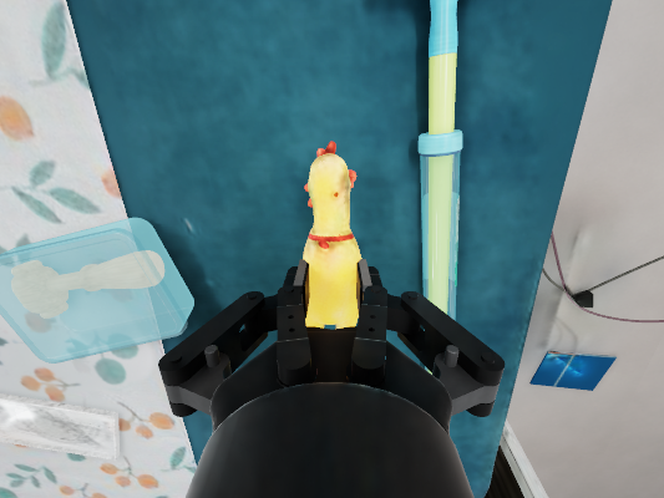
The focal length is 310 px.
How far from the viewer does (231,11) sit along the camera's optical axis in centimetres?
20.8

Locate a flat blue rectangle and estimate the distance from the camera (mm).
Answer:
(577, 370), 1190 mm

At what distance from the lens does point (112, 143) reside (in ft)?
0.80

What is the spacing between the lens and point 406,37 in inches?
8.34

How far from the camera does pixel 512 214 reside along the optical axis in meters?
0.26

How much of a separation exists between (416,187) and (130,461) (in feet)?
1.57

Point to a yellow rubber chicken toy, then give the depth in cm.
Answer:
[329,249], 19.1 cm

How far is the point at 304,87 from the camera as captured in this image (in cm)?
22.6

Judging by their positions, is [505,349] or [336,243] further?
[505,349]

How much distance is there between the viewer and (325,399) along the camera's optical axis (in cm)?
7.3

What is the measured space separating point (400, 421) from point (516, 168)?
0.24m

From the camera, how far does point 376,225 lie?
0.875 ft

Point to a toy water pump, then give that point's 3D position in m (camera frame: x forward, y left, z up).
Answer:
(444, 285), at (0.255, -0.093, -0.030)

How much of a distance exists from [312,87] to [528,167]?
179 millimetres

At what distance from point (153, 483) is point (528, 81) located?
605 mm

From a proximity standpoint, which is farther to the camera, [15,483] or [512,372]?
[15,483]

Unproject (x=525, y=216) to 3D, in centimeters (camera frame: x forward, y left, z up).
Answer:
(26.0, -16.3, 2.8)

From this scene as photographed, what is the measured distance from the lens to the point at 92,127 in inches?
9.36

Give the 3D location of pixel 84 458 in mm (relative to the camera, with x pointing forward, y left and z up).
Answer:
(397, 313, -265)
